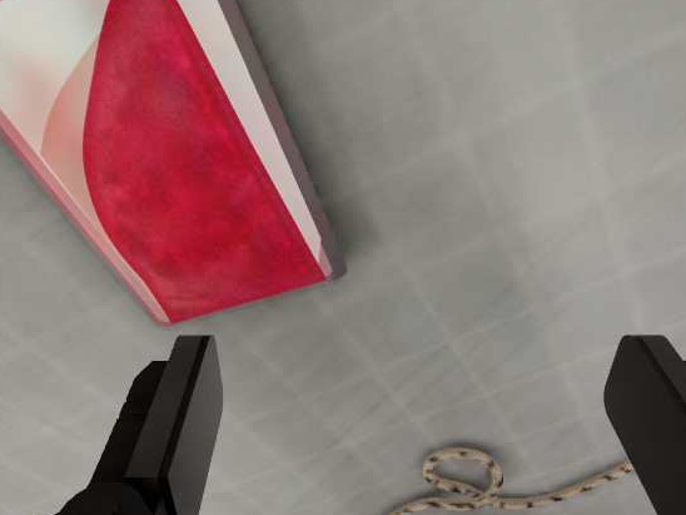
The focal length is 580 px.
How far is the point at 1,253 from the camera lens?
215mm

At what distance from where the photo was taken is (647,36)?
18.0 cm

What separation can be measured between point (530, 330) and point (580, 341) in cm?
2.8

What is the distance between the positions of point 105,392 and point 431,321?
0.507 ft

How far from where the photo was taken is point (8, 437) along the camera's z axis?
0.29m

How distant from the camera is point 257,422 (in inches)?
11.60

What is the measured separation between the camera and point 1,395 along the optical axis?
266 mm

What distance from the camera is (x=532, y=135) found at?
0.20 m

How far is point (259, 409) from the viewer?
287 mm

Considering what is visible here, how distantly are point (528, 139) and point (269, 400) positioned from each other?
6.69 inches

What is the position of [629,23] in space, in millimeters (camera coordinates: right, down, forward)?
(86, -70, 177)

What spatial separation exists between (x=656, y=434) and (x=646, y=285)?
0.530 ft

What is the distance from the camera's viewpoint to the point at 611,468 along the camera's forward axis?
0.35 m

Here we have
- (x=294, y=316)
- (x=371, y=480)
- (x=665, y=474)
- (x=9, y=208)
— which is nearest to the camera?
(x=665, y=474)

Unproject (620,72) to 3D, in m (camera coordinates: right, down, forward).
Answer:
(0.088, -0.059, 0.187)

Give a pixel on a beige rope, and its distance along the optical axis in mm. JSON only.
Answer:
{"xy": [541, 500], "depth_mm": 362}

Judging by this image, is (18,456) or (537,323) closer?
(537,323)

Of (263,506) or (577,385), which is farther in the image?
(263,506)
